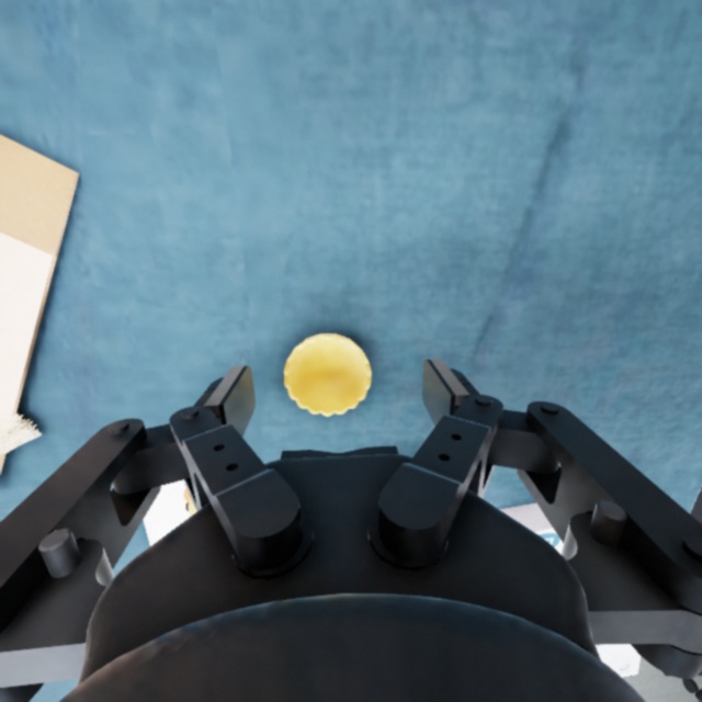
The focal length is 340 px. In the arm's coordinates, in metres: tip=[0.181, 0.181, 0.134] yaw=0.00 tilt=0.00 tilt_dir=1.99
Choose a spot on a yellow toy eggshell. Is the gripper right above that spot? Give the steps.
Yellow toy eggshell: at (312, 365)
Going straight down, the gripper lands at: (338, 351)
Gap right in the image ≈ -0.016 m
Gap up in the image ≈ -0.009 m
Image right, in the arm's axes = (cos(yaw), sin(yaw)) = (cos(0.00), sin(0.00)) = (1.000, 0.000)
Image up, in the arm's axes = (-sin(yaw), cos(yaw)) = (0.000, 1.000)
Move = gap right · image right + gap up · image up = -0.016 · (1.000, 0.000) + (-0.009) · (0.000, 1.000) = (-0.016, -0.009) m
Target = tip + move = (0.181, 0.181) + (-0.016, -0.009) = (0.165, 0.172) m
Distance to move = √((-0.016)² + (-0.009)²) = 0.018 m
Lined up (within 0.02 m)? 0.018 < 0.02, so yes
